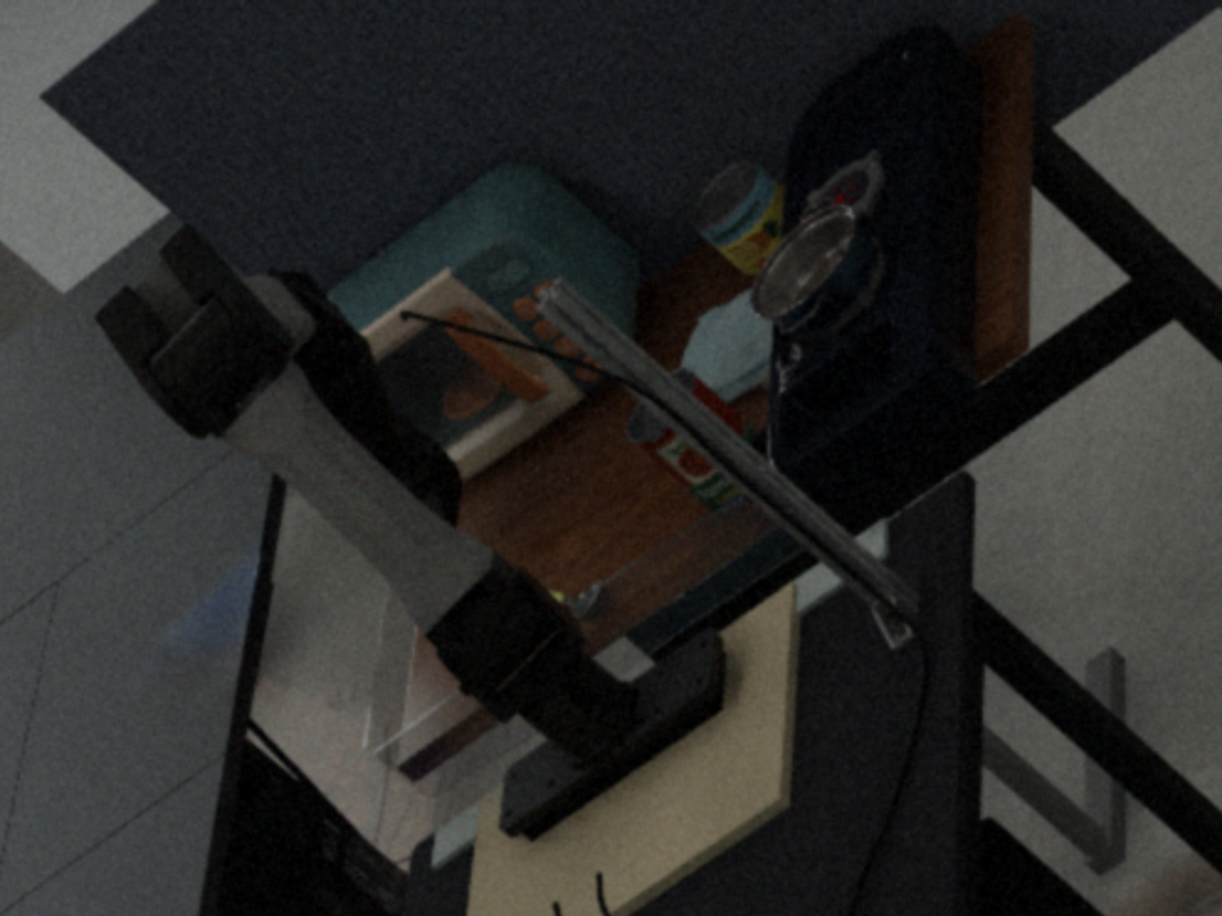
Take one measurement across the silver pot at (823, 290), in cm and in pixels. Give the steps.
Real span ≈ 9.0 cm
Edge pixels: (774, 320), (859, 222)
Apparent span = √((859 − 774)² + (320 − 222)²) = 130 px
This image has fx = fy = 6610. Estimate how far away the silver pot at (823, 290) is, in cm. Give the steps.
Distance = focal length × real span / apparent span = 6610 × 9.0 / 130 = 457.6 cm
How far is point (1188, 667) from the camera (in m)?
5.49
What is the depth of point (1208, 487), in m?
5.65
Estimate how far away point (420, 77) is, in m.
4.92
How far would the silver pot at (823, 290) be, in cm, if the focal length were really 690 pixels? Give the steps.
Distance = focal length × real span / apparent span = 690 × 9.0 / 130 = 47.8 cm
